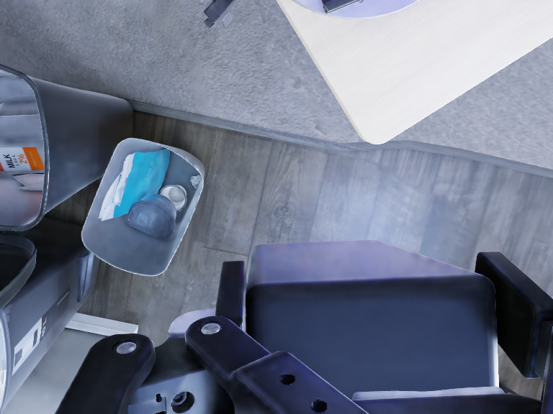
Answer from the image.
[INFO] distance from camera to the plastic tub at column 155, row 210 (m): 1.2
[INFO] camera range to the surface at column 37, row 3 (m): 1.2
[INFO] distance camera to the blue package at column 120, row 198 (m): 1.1
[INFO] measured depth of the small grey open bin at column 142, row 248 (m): 1.2
